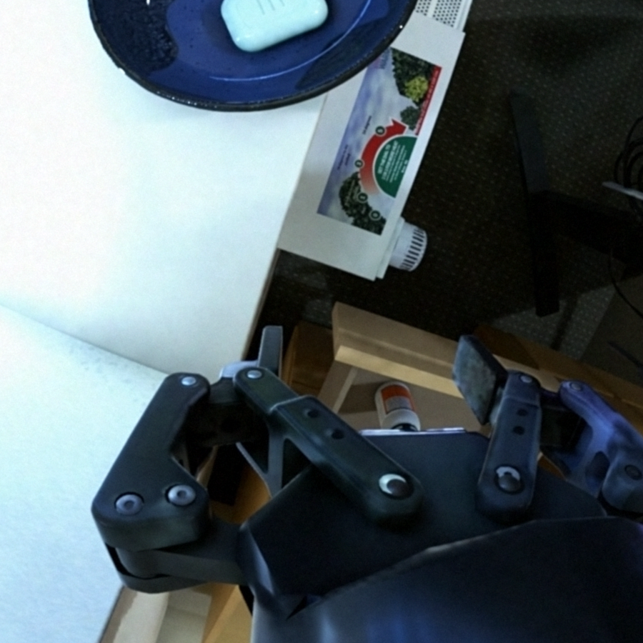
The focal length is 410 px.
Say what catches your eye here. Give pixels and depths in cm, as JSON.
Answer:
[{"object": "container", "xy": [399, 409], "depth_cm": 50.3}]

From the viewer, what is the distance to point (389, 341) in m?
0.482

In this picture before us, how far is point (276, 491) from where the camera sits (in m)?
0.103

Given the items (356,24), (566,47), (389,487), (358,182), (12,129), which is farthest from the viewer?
(566,47)

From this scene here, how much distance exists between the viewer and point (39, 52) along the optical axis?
0.675 feet

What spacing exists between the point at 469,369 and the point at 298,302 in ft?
3.192

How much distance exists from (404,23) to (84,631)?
31.9 cm

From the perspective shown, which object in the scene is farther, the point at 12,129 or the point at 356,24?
the point at 12,129

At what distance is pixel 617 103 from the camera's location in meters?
0.862

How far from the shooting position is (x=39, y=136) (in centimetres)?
23.3

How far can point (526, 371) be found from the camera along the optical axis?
56.1cm

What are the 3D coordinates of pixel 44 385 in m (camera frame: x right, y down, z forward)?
(-0.197, 0.048, 0.240)

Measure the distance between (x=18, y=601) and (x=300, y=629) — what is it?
6.85 inches

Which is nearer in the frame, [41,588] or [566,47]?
[41,588]

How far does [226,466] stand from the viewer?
1.373 metres

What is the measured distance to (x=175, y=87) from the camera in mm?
186

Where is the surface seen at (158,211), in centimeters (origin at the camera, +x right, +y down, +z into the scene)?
(-11.4, -7.7, 26.0)

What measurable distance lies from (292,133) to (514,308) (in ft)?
3.514
